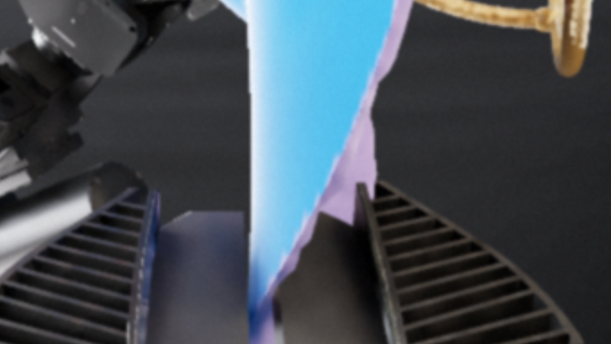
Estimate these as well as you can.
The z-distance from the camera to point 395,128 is 1.80 m.
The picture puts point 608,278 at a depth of 1.71 m.
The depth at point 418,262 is 0.15 m.
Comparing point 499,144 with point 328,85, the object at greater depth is point 499,144.
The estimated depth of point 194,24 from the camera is 1.92 m.
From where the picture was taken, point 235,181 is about 1.89 m away.
